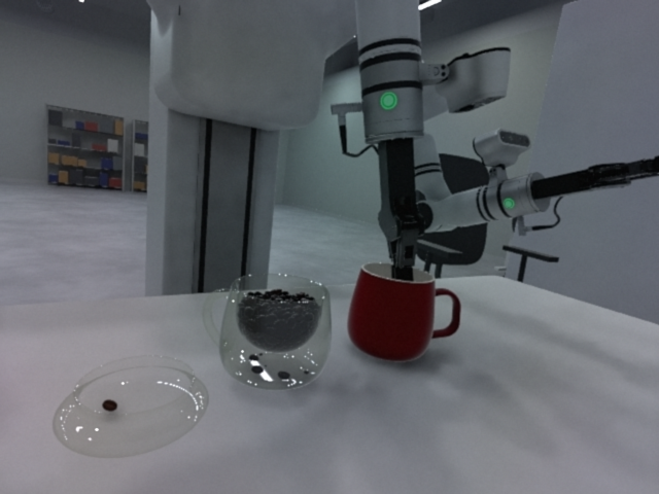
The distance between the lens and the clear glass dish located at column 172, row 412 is 229 millimeters.
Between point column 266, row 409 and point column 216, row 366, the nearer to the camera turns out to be point column 266, row 409.
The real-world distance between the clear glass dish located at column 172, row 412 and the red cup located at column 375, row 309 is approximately 198 millimeters.
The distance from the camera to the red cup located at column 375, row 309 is 359 millimeters.
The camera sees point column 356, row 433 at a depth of 258 millimeters.
